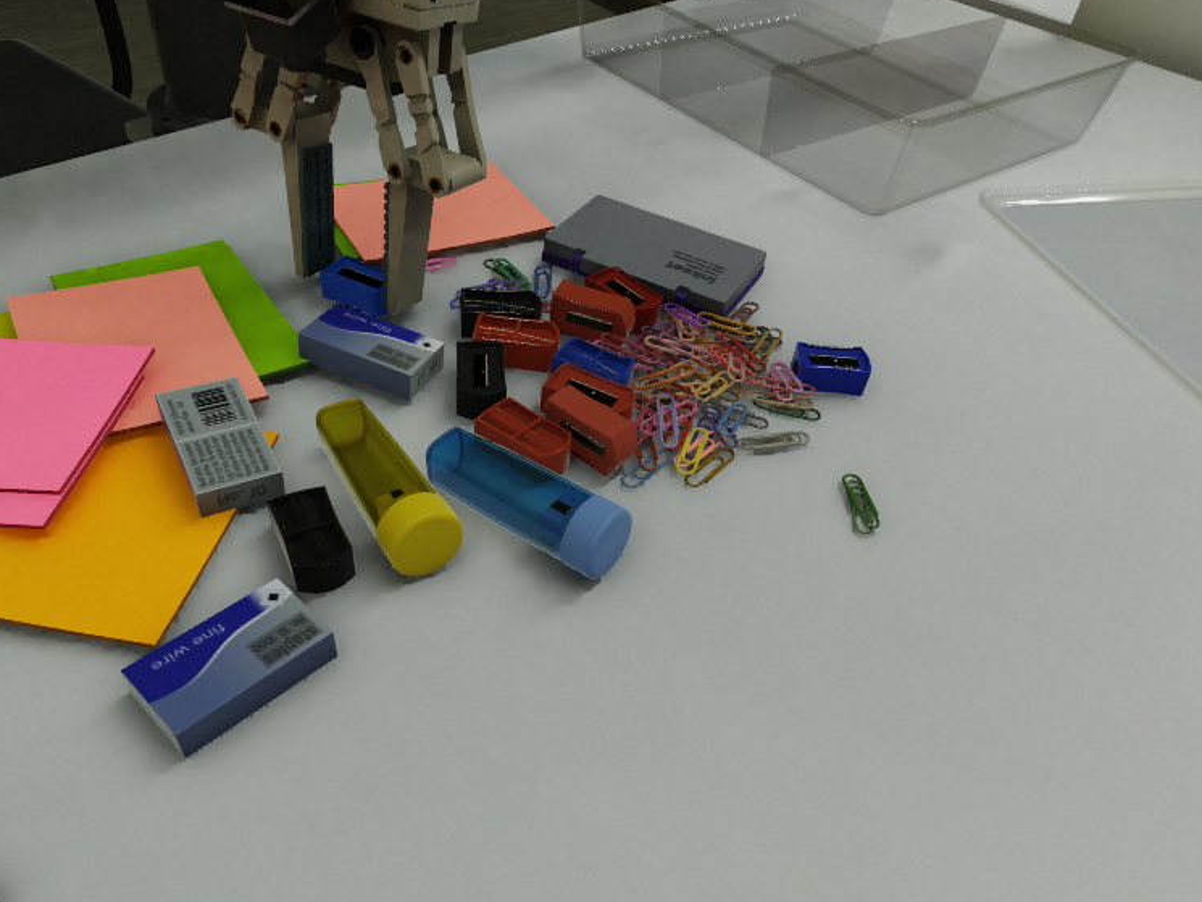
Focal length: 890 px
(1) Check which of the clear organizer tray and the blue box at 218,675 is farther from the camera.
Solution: The clear organizer tray.
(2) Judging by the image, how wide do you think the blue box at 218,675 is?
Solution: It's about 1.2 inches across.
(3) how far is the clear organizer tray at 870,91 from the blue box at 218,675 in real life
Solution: Somewhere around 21.3 inches.
